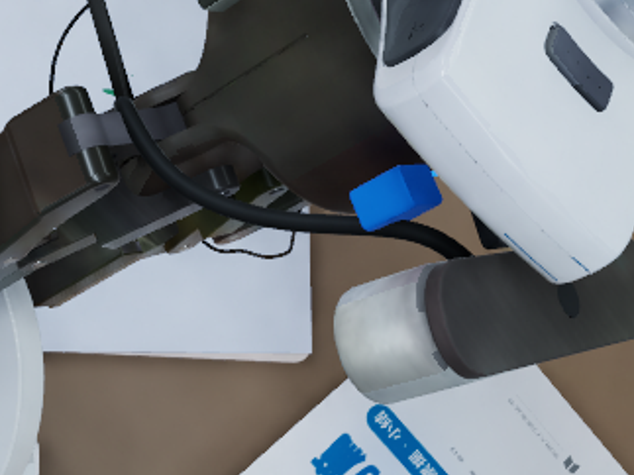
distance from the surface at (613, 50) to the surface at (558, 171) is roughly 39 millimeters
Going straight from the surface at (234, 154) to the surface at (122, 299) covers 394 millimeters.
The range from the camera to the surface at (122, 299) is 786 millimeters.
The nearer to the camera, of the surface at (122, 422) and the surface at (587, 318), is the surface at (587, 318).
